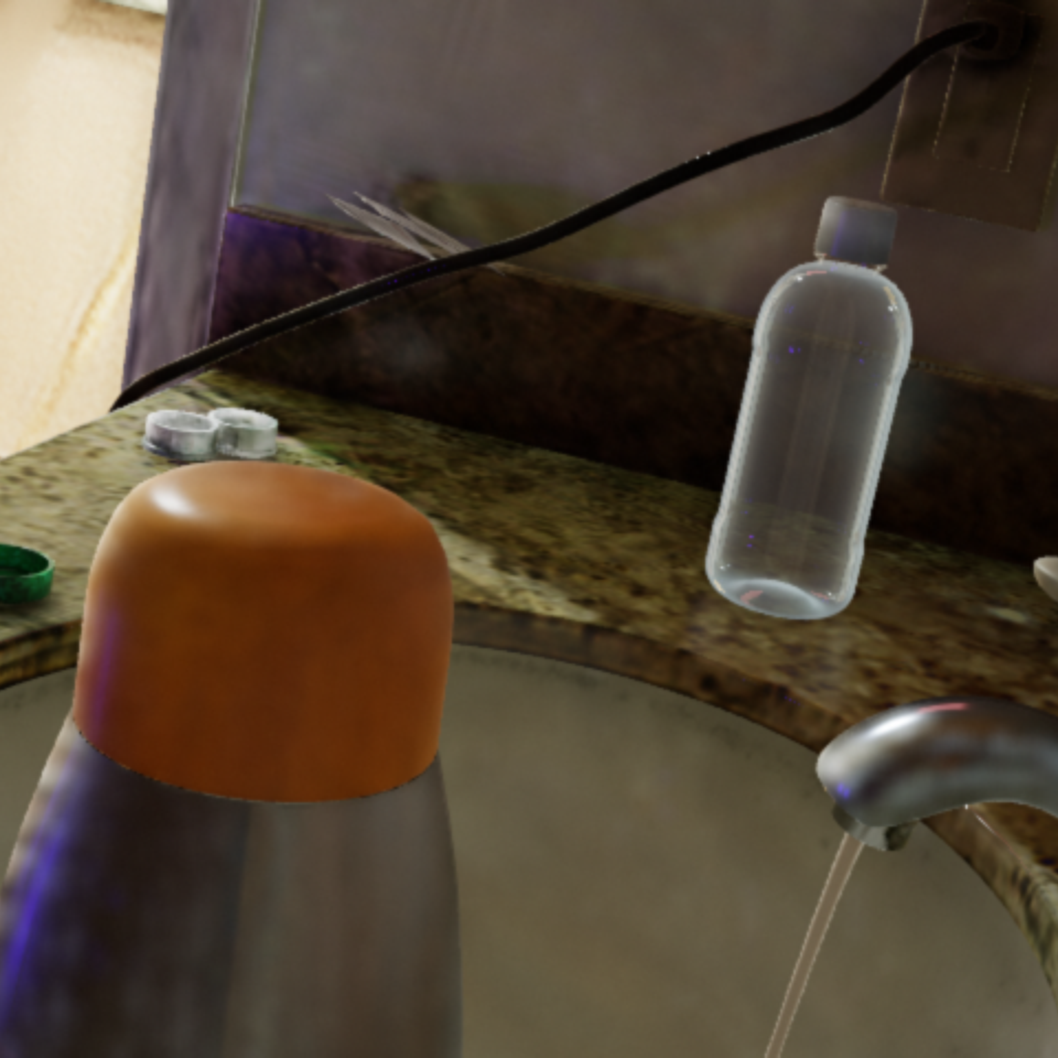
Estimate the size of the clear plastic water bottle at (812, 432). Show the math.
True size ≈ 14.0 cm
Opposite edges: (773, 616), (849, 260)
Size in pixels = √((849 - 773)² + (616 - 260)²) = 364 px
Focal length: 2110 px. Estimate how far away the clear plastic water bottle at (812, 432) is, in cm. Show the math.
Distance = focal length × true size / size in pixels = 2110 × 14.0 / 364 = 81.2 cm
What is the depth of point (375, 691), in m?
0.196
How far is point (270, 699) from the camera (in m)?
0.192
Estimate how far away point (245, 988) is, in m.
0.196
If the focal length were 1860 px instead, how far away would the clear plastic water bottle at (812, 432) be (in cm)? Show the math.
Distance = focal length × true size / size in pixels = 1860 × 14.0 / 364 = 71.5 cm
